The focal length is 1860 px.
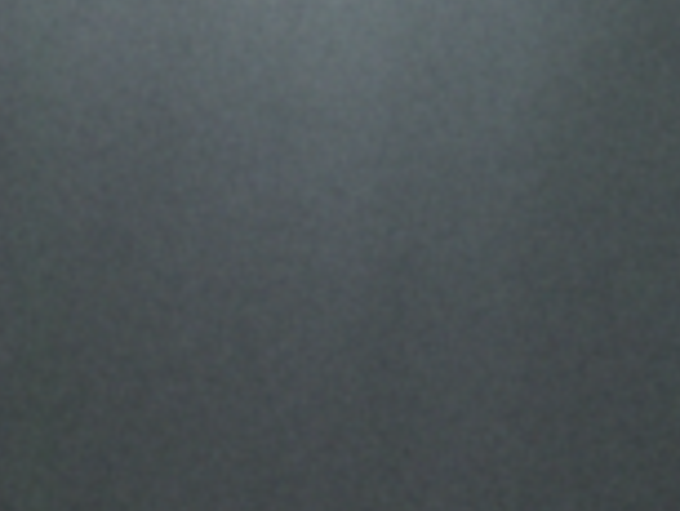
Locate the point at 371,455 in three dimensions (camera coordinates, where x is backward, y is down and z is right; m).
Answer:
(-0.358, 0.039, 0.006)

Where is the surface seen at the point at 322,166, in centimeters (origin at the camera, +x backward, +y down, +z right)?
(-42.6, -2.0, -0.4)

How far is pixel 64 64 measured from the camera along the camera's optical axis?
0.447 meters

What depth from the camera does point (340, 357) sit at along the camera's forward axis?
0.378 m

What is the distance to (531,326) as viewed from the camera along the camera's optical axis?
39.1 cm

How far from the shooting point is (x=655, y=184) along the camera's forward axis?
0.433m

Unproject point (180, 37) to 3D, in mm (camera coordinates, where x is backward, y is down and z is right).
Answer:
(-460, -54, -39)

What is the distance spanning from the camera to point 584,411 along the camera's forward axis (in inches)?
14.68

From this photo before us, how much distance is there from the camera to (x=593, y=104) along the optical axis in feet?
1.494

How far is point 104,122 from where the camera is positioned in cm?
43.1

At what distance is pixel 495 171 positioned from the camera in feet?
1.414

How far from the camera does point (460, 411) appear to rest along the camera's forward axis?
37.0cm
